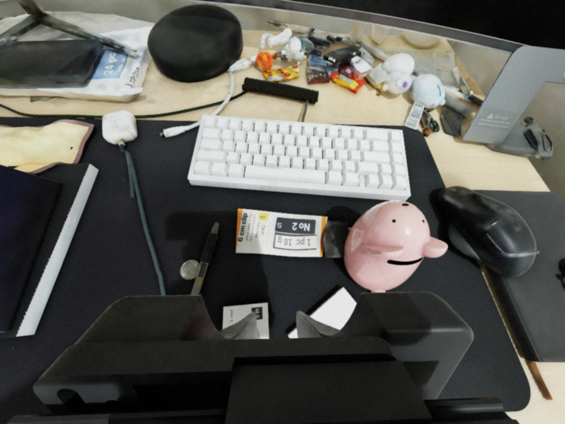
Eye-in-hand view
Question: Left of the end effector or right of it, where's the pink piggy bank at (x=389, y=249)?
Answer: right

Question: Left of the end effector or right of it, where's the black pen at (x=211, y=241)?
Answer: left

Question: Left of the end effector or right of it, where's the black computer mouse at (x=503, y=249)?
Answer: right

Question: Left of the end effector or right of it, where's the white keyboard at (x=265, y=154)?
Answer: left

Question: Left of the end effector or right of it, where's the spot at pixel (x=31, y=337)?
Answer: left

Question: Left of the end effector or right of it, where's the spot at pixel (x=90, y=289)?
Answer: left

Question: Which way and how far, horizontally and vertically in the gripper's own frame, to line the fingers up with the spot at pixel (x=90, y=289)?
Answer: left by 22.0 cm, down by 4.8 cm

